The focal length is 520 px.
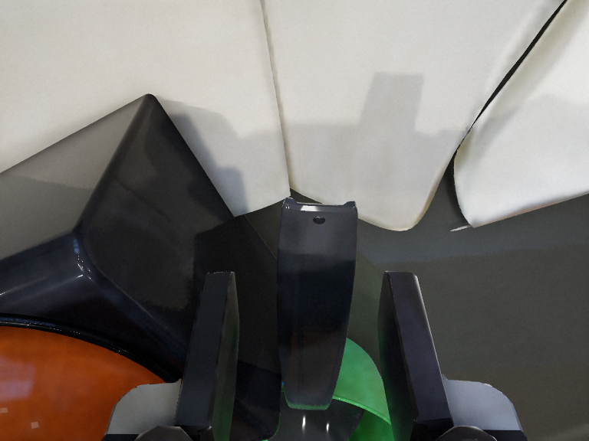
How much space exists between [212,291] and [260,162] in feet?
0.262

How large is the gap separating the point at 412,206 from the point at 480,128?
0.039 m

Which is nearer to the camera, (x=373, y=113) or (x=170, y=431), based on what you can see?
(x=170, y=431)

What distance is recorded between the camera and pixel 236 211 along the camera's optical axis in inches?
7.59

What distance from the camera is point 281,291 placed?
0.138 m

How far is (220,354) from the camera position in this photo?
3.89 inches

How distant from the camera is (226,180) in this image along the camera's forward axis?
0.610 ft

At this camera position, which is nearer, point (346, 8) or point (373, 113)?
point (346, 8)

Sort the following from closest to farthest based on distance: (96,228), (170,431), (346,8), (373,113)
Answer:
(170,431), (96,228), (346,8), (373,113)

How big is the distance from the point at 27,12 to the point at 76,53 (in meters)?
0.017

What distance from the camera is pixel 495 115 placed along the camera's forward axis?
0.173 meters

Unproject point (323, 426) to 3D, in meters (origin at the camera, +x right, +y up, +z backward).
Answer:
(0.015, -0.109, -0.277)

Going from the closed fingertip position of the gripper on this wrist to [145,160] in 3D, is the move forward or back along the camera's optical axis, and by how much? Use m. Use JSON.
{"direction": "forward", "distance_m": 0.027}

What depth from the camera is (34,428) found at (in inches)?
4.50

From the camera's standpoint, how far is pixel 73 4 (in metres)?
0.155

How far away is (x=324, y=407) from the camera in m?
0.197

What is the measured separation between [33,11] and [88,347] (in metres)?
0.102

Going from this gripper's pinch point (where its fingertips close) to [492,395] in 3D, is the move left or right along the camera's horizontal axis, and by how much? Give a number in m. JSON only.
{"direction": "right", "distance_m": 0.033}

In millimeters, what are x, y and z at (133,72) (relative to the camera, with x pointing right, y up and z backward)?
(-51, 47, -166)

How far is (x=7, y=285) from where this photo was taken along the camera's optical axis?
121 mm

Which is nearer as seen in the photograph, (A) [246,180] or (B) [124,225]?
(B) [124,225]

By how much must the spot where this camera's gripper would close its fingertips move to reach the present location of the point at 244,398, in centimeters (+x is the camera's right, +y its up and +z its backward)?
(-1.8, -3.5, -3.0)

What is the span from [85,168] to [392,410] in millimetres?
101

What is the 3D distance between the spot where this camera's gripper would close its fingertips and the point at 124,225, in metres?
0.049

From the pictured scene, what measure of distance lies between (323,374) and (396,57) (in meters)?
0.106

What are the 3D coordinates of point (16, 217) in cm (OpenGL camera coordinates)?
(-7.6, 0.1, -14.2)

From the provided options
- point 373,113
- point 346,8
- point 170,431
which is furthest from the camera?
point 373,113
